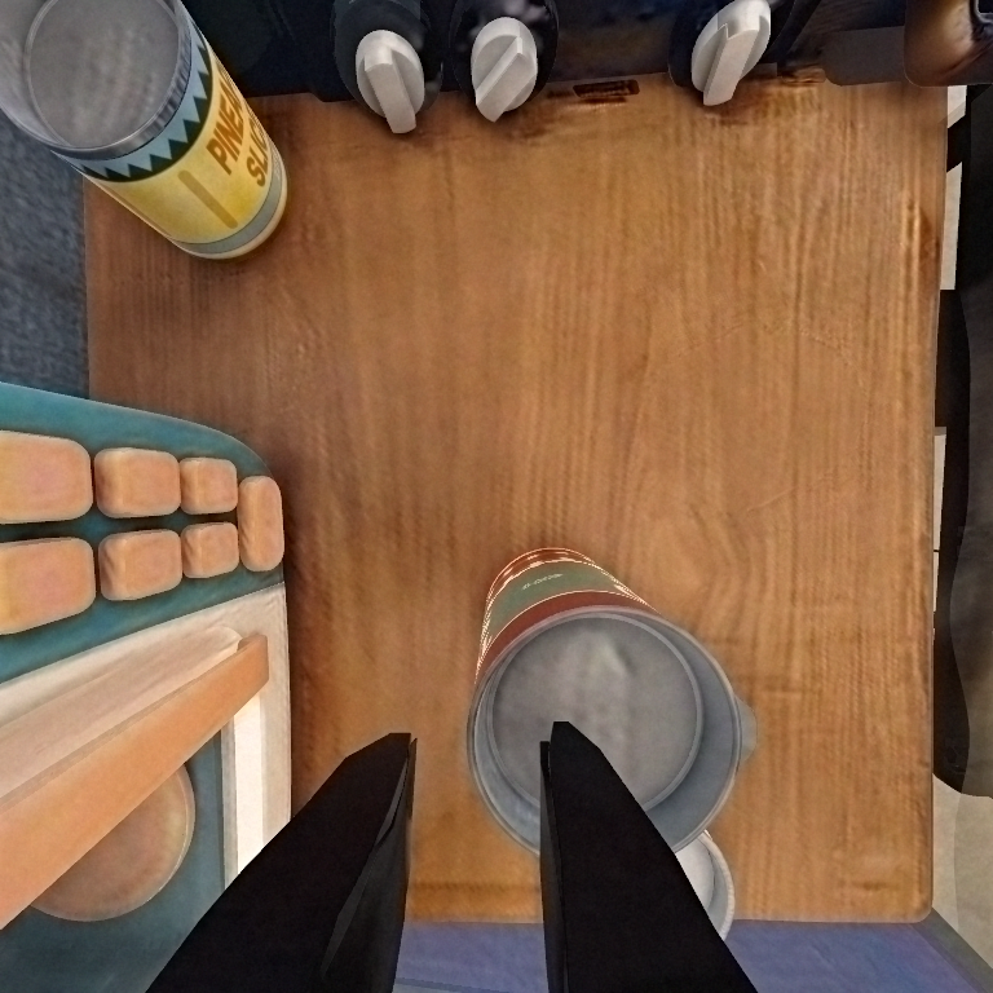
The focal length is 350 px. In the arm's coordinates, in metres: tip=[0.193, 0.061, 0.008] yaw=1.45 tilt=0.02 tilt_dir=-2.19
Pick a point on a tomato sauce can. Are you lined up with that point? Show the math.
Tomato sauce can: pixel (551, 569)
Going straight down, the gripper lands at: (482, 730)
Offset right in the picture ≈ 0.023 m
Offset up in the picture ≈ 0.034 m
Picture right, in the arm's axes = (cos(yaw), sin(yaw)) = (cos(1.45), sin(1.45)) = (0.121, 0.993)
Picture up, in the arm's axes = (-sin(yaw), cos(yaw)) = (-0.993, 0.121)
Move = offset right × picture right + offset up × picture up = 0.023 × (0.121, 0.993) + 0.034 × (-0.993, 0.121) = (-0.031, 0.027) m
Goal = tip + move = (0.193, 0.061) + (-0.031, 0.027) = (0.162, 0.088) m
Length of the move = √((-0.031)² + 0.027²) = 0.041 m
Lined up (within 0.02 m)? 0.041 ≥ 0.02, so no
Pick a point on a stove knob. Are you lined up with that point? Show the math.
Stove knob: pixel (726, 58)
Going straight down, the gripper lands at: (482, 730)
Offset right in the picture ≈ 0.094 m
Offset up in the picture ≈ 0.235 m
Picture right, in the arm's axes = (cos(yaw), sin(yaw)) = (cos(1.45), sin(1.45)) = (0.121, 0.993)
Picture up, in the arm's axes = (-sin(yaw), cos(yaw)) = (-0.993, 0.121)
Move = offset right × picture right + offset up × picture up = 0.094 × (0.121, 0.993) + 0.235 × (-0.993, 0.121) = (-0.222, 0.122) m
Goal = tip + move = (0.193, 0.061) + (-0.222, 0.122) = (-0.029, 0.183) m
Length of the move = √((-0.222)² + 0.122²) = 0.253 m
Lined up (within 0.02 m)? 0.253 ≥ 0.02, so no
